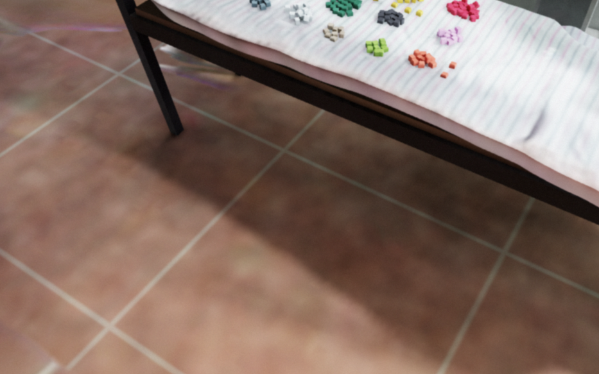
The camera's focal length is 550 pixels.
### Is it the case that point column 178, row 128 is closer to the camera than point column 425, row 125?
no

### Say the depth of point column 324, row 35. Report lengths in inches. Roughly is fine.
38

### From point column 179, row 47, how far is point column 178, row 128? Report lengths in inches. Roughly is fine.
15

